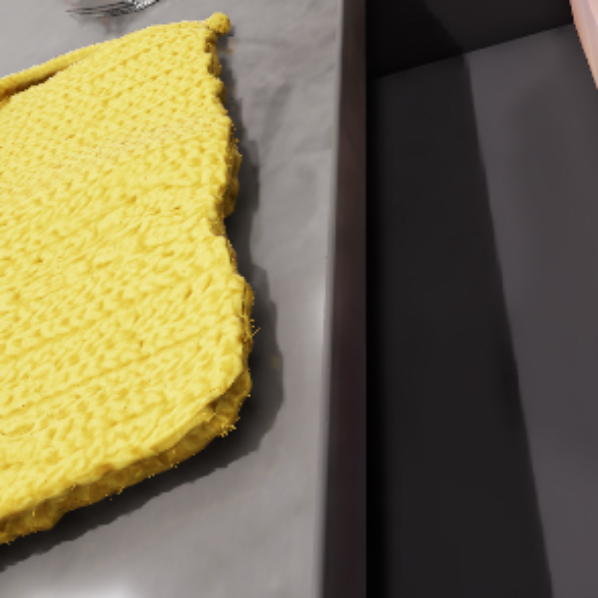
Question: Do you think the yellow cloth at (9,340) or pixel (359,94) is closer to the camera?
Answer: the yellow cloth at (9,340)

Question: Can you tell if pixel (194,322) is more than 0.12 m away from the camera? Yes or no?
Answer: yes

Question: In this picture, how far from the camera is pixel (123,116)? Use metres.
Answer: 0.414 m

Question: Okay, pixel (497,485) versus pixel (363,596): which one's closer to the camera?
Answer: pixel (363,596)

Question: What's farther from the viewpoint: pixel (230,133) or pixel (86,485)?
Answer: pixel (230,133)

